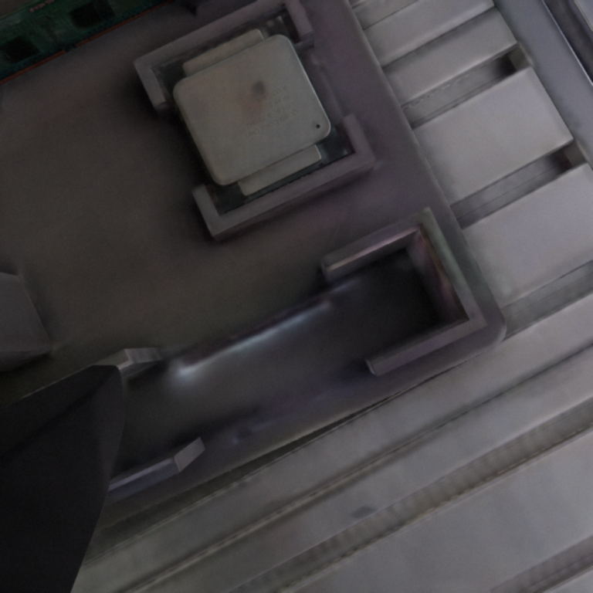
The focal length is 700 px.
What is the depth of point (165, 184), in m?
0.240
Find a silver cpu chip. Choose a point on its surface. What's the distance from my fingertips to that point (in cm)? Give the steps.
Where the fingertips would meet: pixel (370, 399), depth: about 11.0 cm
Silver cpu chip: pixel (280, 134), depth: about 22.4 cm
Forward = object depth - fingertip depth = 22.4 - 11.0 = 11.4 cm
Right of the fingertips: about -1.7 cm
Down from the fingertips: about -6.8 cm
Total distance = sqrt(forward^2 + right^2 + down^2) = sqrt(11.4^2 + (-1.7)^2 + (-6.8)^2) = 13.4 cm
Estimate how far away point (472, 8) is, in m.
0.247
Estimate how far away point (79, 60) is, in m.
0.244
